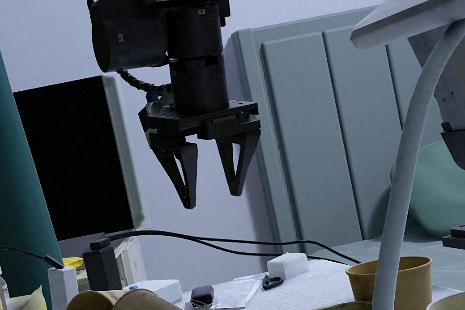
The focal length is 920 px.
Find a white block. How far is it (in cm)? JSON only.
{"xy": [290, 261], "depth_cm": 121.1}
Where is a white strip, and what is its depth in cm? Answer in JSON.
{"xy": [241, 298], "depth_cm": 113.3}
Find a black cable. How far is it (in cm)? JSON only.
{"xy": [139, 231], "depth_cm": 124.1}
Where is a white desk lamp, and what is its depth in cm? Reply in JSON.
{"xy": [411, 23], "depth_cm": 43.0}
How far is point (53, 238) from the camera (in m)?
1.676
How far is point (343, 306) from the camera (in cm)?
74.3
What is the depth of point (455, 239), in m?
1.139
